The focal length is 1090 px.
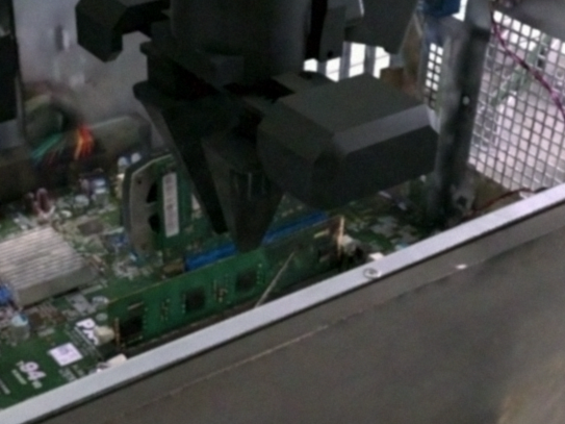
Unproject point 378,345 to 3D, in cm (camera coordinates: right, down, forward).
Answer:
(2.6, 3.6, 29.8)

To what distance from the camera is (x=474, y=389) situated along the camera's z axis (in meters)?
0.34

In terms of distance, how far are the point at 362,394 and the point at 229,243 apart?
0.860ft

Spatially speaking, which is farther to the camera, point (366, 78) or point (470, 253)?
point (366, 78)

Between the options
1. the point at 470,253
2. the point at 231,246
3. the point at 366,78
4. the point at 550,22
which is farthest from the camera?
the point at 231,246

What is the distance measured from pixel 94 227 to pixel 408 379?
0.31 metres

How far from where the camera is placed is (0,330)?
1.672 ft

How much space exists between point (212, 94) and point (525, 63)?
0.15 m

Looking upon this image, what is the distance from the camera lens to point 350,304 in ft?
0.94

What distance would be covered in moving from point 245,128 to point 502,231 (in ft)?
0.50

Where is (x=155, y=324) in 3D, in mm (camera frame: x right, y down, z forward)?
(-59, 52, 499)

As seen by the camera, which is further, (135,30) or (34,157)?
(34,157)

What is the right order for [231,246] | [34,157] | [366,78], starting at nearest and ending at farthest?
[366,78], [231,246], [34,157]

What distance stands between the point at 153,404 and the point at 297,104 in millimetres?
178

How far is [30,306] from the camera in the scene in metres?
0.53

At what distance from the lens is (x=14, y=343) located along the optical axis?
19.78 inches

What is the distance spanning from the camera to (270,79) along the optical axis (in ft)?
1.44

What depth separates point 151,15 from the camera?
49.0cm

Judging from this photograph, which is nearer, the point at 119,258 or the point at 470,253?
the point at 470,253

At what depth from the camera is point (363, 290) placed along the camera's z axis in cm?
29.4

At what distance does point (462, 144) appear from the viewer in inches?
23.12

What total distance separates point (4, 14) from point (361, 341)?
34.3 cm

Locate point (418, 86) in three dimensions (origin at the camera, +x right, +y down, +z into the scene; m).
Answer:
(0.071, -0.065, 0.582)
